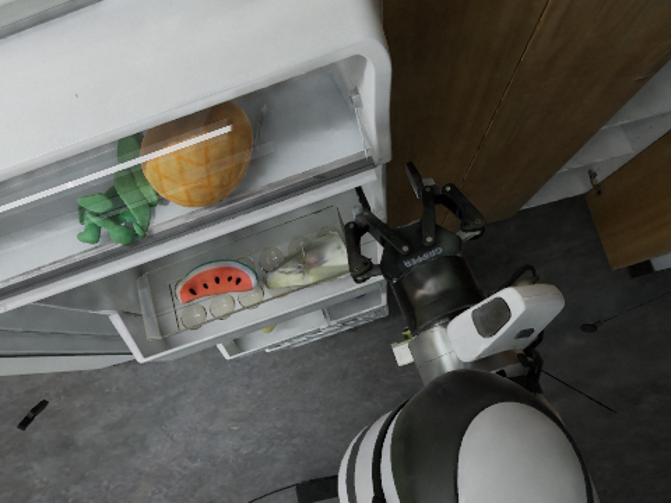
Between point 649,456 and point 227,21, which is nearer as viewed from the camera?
point 227,21

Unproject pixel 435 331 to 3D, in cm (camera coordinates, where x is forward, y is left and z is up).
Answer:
(32.0, -8.1, -6.5)

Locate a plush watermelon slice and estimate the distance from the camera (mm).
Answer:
[195, 288], 627 mm

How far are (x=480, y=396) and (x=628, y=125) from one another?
1593 mm

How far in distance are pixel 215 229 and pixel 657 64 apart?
92.4 centimetres

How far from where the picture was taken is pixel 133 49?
0.26 meters

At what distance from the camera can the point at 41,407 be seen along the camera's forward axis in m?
0.19

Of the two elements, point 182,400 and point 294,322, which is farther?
point 182,400

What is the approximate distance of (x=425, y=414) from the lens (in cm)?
19.6

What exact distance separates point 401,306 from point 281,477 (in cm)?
167.3

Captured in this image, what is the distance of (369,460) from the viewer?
23.8 centimetres

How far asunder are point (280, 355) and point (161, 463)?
0.71m

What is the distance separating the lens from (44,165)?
263 millimetres

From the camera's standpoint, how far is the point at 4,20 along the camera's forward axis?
9.79 inches

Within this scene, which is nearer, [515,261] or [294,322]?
[294,322]

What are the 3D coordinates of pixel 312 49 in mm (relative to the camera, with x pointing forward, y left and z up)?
(252, 14, 128)

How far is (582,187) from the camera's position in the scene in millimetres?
1704

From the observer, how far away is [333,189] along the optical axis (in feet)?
1.16
